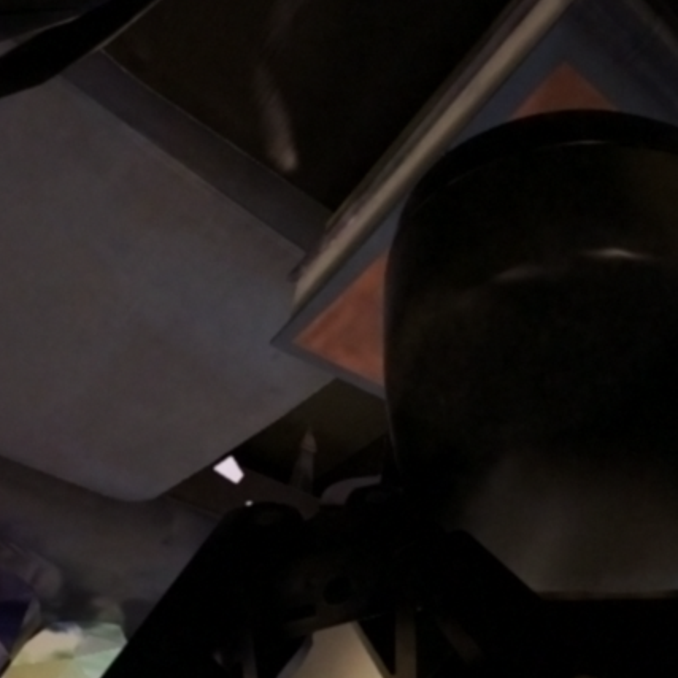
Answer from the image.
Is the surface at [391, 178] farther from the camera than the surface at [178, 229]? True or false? False
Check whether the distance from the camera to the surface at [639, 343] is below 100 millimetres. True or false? True
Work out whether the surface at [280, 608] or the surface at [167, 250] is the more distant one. surface at [167, 250]
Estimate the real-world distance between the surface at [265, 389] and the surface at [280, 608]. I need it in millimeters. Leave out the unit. 721
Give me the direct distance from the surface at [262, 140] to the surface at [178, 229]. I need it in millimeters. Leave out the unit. 429
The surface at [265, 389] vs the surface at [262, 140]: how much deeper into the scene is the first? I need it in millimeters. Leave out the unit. 577
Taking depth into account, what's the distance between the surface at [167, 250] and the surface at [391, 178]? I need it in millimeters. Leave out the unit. 482
